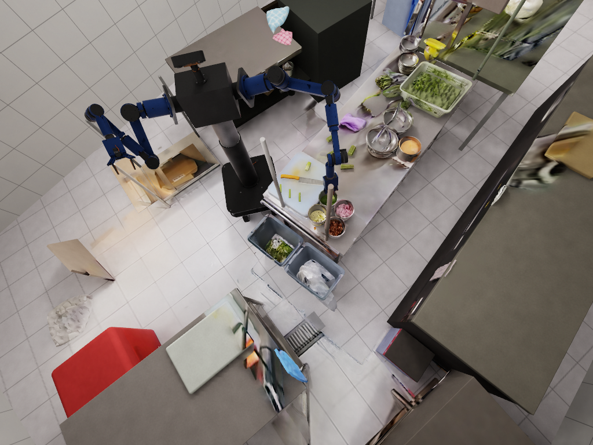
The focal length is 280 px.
which one is more distant the gray waste bin at x=274, y=238 or the pale rectangular slab at x=193, y=366
Answer:
gray waste bin
I'm trying to figure out if the stacked steel bowls at x=405, y=68 or the spot at pixel x=122, y=139 is closer to the camera. Which?
Answer:
spot at pixel x=122, y=139
how far between the stacked steel bowls at x=405, y=68 and the gray waste bin at x=274, y=238
Answer in feet. Leave out the unit.
Answer:
5.6
Give me the depth of the spot at pixel x=580, y=314. Answer in feet. Leave out the unit.
Answer:
5.2
Please determine how far apart the pale rectangular slab at x=193, y=366 and the spot at pixel x=580, y=314 are. Answer in feet. Leave out the unit.
Answer:
7.3
